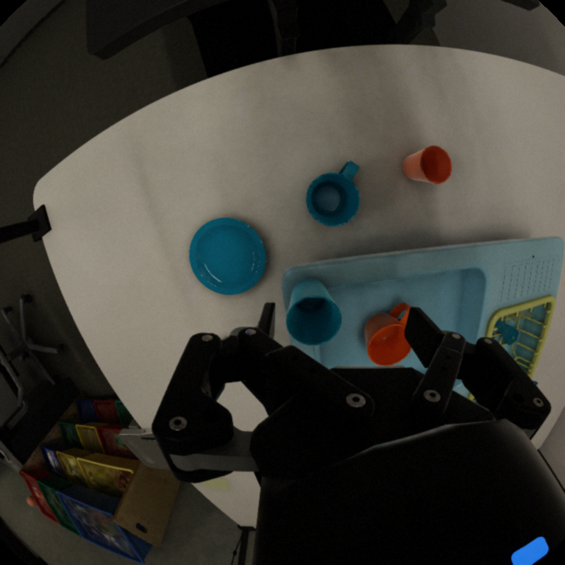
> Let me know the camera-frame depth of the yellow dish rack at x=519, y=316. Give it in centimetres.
27.8cm
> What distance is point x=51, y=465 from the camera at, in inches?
31.5in
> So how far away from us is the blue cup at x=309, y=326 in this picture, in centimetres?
22.0cm
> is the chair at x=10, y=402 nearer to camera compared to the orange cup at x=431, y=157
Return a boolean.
false
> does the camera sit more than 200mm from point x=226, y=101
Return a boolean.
true
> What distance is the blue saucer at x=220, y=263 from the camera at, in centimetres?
32.2cm
